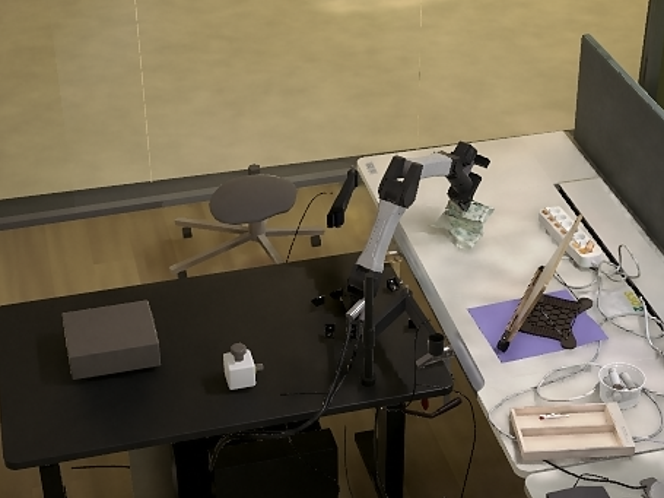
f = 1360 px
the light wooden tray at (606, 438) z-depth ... 3.46 m
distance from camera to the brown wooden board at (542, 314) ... 3.90 m
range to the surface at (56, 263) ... 5.42 m
